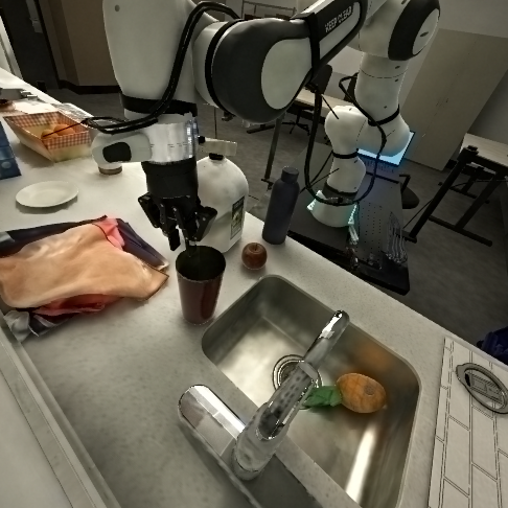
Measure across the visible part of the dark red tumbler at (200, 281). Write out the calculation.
True size ~ 15.4 cm
Opposite edges: (200, 245), (200, 323)
Size in the image = 323 - 245 = 78 px
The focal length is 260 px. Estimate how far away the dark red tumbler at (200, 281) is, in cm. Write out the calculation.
Distance from the camera = focal length * true size / size in the image = 260 * 15.4 / 78 = 51.3 cm
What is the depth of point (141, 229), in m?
0.706
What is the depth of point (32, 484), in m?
0.181
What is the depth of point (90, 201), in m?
0.767
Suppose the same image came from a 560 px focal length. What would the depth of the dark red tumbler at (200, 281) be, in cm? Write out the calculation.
Distance from the camera = focal length * true size / size in the image = 560 * 15.4 / 78 = 110.6 cm
